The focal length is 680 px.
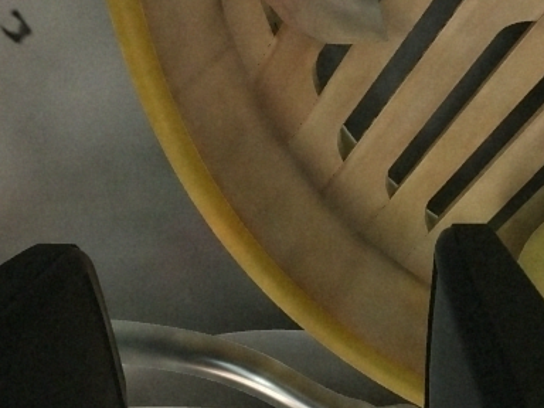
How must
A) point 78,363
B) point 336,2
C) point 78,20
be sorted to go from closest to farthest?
point 78,363
point 336,2
point 78,20

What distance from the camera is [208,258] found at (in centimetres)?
23.9

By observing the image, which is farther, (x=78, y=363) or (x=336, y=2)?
(x=336, y=2)

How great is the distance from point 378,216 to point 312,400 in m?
0.05

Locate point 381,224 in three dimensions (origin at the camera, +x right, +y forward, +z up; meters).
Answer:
(0.029, 0.176, -0.005)

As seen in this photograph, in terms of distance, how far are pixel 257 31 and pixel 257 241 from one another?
4.8 cm

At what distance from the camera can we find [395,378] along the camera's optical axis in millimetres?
149

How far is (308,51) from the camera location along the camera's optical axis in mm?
158

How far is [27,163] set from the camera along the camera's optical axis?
0.792ft

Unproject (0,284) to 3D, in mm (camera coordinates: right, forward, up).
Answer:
(-24, 65, -7)

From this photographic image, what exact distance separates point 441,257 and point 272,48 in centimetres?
10.6

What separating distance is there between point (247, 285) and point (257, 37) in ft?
0.34

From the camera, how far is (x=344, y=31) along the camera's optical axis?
14.4 centimetres

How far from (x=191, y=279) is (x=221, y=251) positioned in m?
0.02

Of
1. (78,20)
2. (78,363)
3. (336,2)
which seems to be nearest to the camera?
(78,363)

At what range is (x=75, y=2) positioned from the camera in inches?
7.99

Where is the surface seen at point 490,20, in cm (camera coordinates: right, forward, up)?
(4.6, 14.0, 3.8)

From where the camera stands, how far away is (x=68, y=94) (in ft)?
0.72

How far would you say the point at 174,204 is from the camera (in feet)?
0.76

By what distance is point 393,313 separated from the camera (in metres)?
0.17

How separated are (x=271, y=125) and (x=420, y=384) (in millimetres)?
71

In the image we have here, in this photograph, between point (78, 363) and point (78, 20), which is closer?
point (78, 363)

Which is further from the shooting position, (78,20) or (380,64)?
(78,20)
